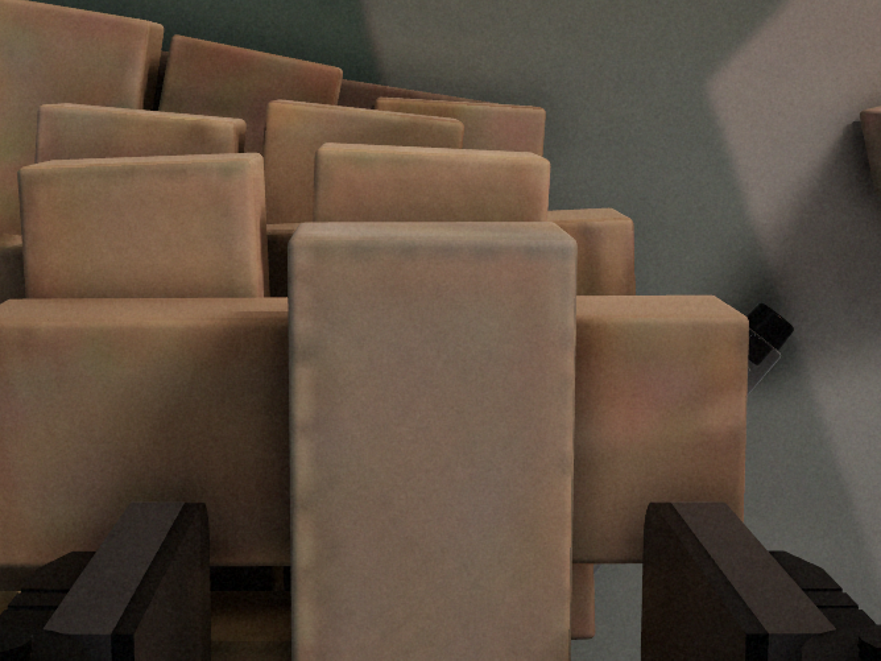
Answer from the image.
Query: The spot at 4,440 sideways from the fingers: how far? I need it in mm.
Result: 41 millimetres left
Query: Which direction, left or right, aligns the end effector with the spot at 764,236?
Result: right
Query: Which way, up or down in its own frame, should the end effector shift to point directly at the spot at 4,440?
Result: up
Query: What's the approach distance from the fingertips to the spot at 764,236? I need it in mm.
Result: 114 millimetres
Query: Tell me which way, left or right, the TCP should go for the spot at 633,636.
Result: right
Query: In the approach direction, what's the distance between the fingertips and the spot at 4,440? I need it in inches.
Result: 0.3 inches
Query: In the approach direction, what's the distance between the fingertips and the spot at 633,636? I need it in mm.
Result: 114 millimetres
